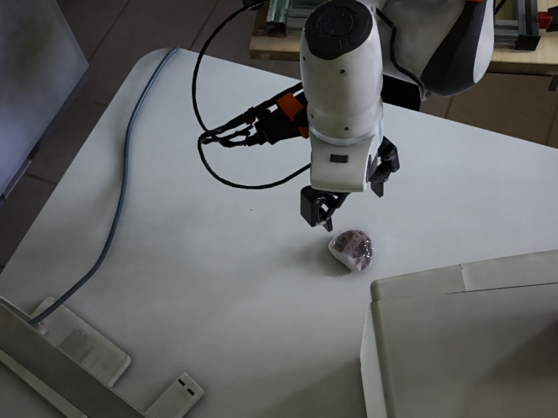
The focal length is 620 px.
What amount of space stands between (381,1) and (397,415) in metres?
0.42

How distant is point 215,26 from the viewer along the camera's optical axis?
227.2cm

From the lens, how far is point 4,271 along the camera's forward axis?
1.04m

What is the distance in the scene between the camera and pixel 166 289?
100.1 cm

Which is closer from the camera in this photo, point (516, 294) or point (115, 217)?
point (516, 294)

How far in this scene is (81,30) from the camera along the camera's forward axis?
2.31m

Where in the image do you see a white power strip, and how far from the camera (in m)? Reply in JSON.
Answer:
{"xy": [185, 395], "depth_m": 0.893}

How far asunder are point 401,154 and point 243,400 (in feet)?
1.61

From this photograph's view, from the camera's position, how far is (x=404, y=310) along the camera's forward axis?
0.64 metres

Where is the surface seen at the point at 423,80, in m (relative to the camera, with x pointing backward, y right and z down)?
(-0.672, 0.156, -0.138)

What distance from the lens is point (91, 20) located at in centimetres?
233.3

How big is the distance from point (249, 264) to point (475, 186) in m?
0.40

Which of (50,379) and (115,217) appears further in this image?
(115,217)

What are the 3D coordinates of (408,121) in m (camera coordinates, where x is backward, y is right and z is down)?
(-1.115, 0.232, -0.156)

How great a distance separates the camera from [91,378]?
626 mm

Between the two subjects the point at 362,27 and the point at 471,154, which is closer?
the point at 362,27

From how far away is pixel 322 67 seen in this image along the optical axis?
619 millimetres

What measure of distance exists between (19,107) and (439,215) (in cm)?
135.4
